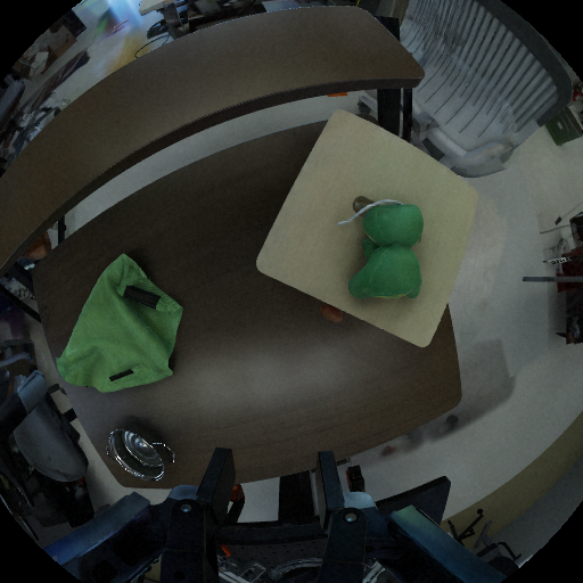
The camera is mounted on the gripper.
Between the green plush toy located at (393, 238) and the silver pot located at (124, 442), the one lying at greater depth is the silver pot.
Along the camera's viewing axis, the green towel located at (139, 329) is 255 mm out.
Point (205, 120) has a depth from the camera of 148 mm.
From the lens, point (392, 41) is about 142 mm away.
